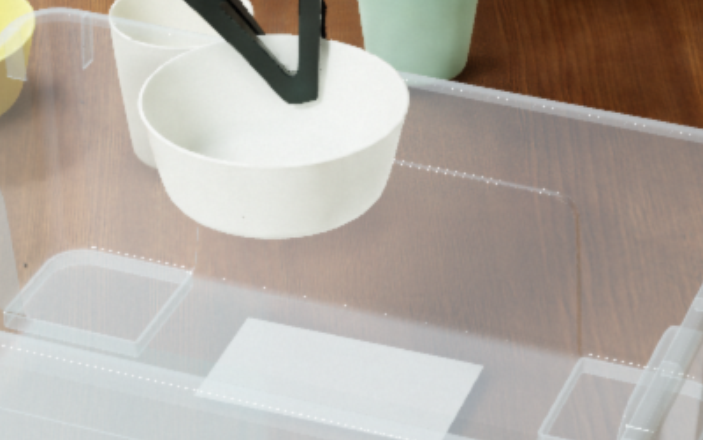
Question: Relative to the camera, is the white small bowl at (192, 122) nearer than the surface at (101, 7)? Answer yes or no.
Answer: yes

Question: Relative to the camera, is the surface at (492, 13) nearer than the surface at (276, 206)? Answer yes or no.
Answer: no

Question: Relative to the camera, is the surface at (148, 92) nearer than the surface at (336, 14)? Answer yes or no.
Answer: yes

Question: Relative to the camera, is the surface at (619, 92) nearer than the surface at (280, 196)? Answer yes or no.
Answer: no

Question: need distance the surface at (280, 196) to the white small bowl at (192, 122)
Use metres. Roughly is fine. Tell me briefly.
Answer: Around 0.1 metres, point to point.

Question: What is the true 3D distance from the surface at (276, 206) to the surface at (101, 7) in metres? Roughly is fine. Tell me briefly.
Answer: That's roughly 0.5 metres.

